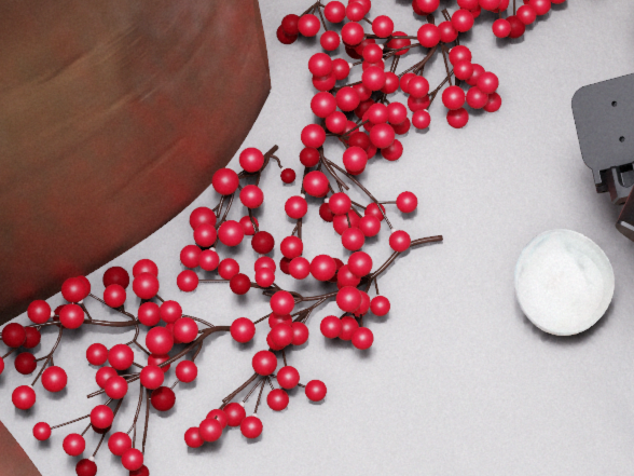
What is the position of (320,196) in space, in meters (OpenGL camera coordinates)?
(0.002, 0.025, -1.608)

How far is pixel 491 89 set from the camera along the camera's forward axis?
158.9 centimetres

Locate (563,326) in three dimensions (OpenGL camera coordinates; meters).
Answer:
(0.145, -0.052, -1.583)

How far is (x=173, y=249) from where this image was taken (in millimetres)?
1616

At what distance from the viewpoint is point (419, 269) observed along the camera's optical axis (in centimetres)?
161.2

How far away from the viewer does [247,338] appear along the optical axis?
1573mm

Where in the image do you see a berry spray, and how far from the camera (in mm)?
[357,230], 1583 mm

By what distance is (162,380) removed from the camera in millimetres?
1551

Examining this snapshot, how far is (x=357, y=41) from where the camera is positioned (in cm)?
158.3

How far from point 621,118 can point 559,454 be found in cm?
23.6

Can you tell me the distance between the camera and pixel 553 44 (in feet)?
5.36

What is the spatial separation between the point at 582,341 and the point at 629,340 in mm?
28

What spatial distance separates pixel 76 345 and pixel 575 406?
30.0cm

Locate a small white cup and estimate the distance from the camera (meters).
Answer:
(546, 270), 1.590 meters

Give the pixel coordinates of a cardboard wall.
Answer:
(0, 467)

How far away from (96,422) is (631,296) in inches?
12.97

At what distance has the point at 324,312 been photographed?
1608mm
